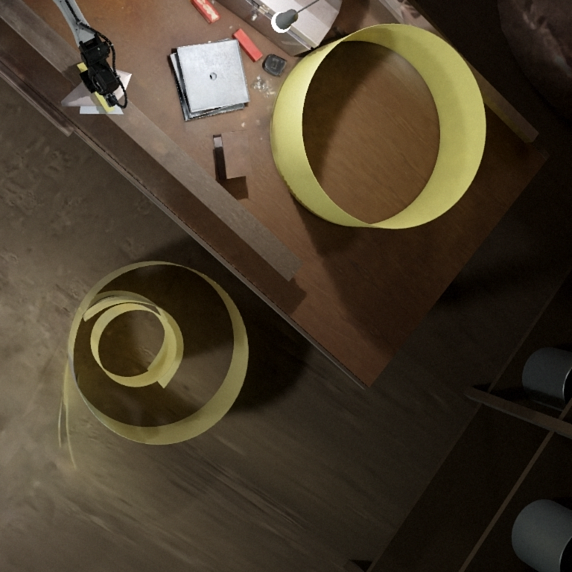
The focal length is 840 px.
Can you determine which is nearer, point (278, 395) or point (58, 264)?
point (58, 264)

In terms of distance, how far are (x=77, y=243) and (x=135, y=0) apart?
1146 millimetres

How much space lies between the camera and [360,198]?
3.348 m

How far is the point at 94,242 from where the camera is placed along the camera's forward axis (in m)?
3.701

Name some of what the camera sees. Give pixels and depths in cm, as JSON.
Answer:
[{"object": "plain red box", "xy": [247, 46], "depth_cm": 309.8}, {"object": "wide yellow ring", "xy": [459, 162], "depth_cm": 327.4}, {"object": "rusty girder offcut", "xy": [237, 164], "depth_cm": 305.9}, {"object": "silver metal plate", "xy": [197, 80], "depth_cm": 305.3}, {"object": "pinkish-grey offcut", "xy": [80, 100], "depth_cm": 285.3}]

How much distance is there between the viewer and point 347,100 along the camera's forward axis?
329.1 cm

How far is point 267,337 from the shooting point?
3998mm

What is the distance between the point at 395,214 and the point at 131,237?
118.7 centimetres

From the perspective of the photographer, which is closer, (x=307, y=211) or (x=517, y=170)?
(x=307, y=211)

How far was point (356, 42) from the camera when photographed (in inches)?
129.19

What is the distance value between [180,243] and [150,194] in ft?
2.537

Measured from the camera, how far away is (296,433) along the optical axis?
4.097m

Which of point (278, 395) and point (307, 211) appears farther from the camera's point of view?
point (278, 395)

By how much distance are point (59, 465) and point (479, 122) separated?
91.36 inches

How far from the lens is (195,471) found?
3951 millimetres

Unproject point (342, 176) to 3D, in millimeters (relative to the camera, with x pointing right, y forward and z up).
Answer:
(225, 3314, 431)

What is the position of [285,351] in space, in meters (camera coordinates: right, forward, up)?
(-0.002, 4.035, -0.317)

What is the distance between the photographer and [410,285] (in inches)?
136.23
